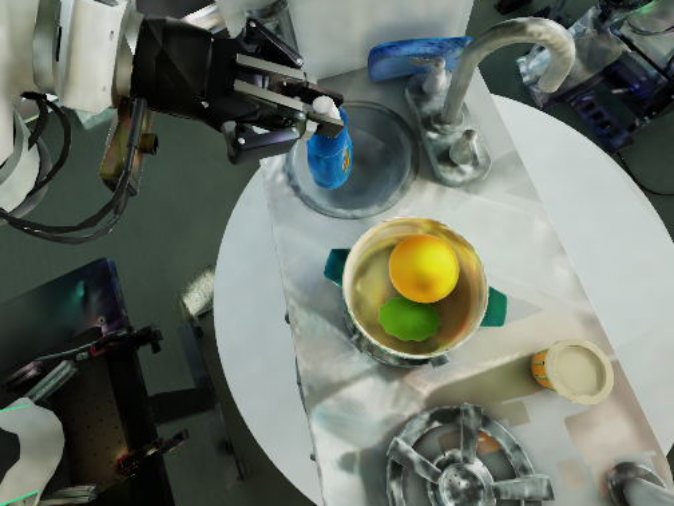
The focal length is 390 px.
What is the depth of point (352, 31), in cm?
46.8
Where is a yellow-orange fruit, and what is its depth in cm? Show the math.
Location: (436, 269)
Edges: (389, 268), (458, 268)
Size in pixels = 458 - 389 = 69 px
Actual size: about 6.0 cm
Depth = focal length * actual size / size in pixels = 390 * 6.0 / 69 = 33.9 cm
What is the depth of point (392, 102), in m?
0.504
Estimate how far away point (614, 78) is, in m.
1.612
